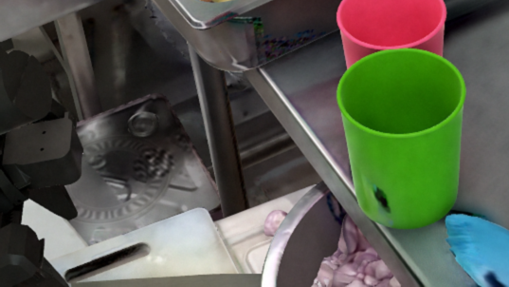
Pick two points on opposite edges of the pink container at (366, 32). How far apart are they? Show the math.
True size ~ 8.7 cm
Opposite edges: (339, 27), (446, 13)
Size in the image = sqrt((446 - 339)**2 + (27 - 13)**2) = 108 px
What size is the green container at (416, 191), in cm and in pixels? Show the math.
True size ~ 14.2 cm
Opposite edges: (401, 48), (401, 229)
Size in the image = 229 - 48 = 181 px
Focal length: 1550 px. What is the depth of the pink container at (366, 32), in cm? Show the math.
Distance from the camera = focal length * true size / size in the image = 1550 * 8.7 / 108 = 124.9 cm
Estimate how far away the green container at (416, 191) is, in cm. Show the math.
Distance from the camera = focal length * true size / size in the image = 1550 * 14.2 / 181 = 121.6 cm
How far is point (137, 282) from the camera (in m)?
1.440
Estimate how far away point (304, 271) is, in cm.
133.3
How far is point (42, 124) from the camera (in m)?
1.274
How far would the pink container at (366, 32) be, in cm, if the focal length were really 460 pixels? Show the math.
Distance from the camera = focal length * true size / size in the image = 460 * 8.7 / 108 = 37.1 cm
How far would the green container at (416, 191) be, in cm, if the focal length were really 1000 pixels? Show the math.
Distance from the camera = focal length * true size / size in the image = 1000 * 14.2 / 181 = 78.5 cm
